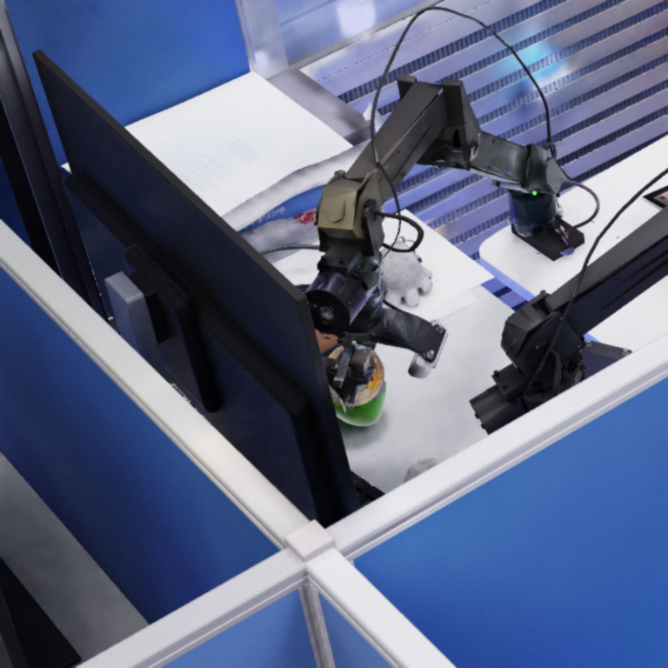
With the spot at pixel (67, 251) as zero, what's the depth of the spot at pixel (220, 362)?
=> -0.37 metres
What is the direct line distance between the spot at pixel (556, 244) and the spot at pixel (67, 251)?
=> 0.64 metres
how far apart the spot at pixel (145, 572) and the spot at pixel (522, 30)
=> 1.38 metres
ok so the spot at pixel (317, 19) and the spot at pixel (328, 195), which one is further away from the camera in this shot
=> the spot at pixel (317, 19)
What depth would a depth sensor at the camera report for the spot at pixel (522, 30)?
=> 3.42 metres
